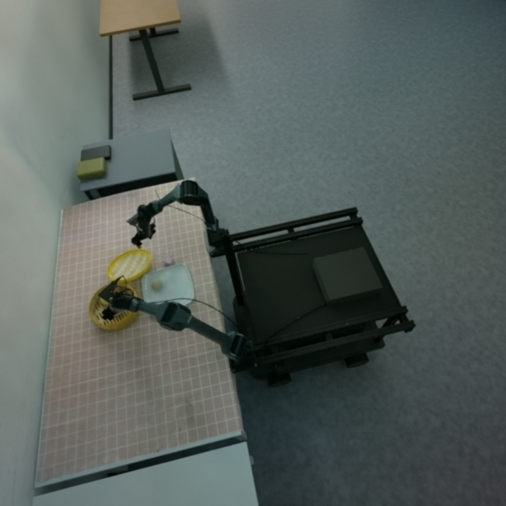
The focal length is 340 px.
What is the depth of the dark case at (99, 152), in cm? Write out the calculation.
Real size: about 19.7 cm
Edges: (81, 153), (111, 152)
Size in the image = sqrt((111 - 81)^2 + (153 - 152)^2) = 30 px
Depth = focal length * real size / size in the image = 340 * 19.7 / 30 = 223.3 cm
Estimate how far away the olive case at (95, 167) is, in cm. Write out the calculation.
Real size: about 17.3 cm
Edges: (77, 171), (106, 165)
Size in the image = sqrt((106 - 77)^2 + (171 - 165)^2) = 30 px
Depth = focal length * real size / size in the image = 340 * 17.3 / 30 = 196.1 cm
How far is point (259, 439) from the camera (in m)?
1.973
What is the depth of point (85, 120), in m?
2.805
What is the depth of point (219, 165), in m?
3.159
